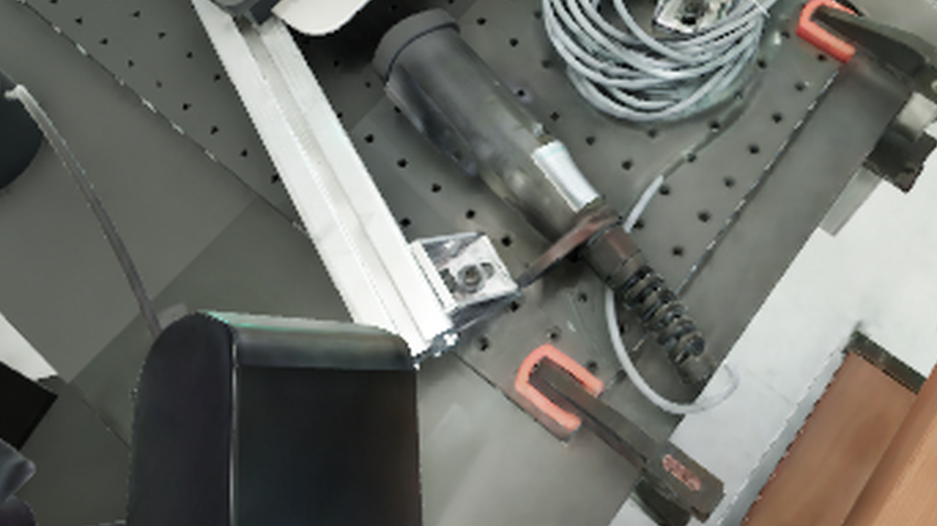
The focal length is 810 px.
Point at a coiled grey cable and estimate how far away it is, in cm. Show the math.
Position in the image: (631, 53)
Edge pixels: (543, 0), (774, 0)
Size in the image = 774 - 543 = 231 px
Physical size: about 13.1 cm
Distance from the camera = focal length * physical size / size in the image = 810 * 13.1 / 231 = 45.9 cm
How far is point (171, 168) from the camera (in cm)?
47.7
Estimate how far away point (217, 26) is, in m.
0.458
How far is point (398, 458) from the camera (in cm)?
12.1
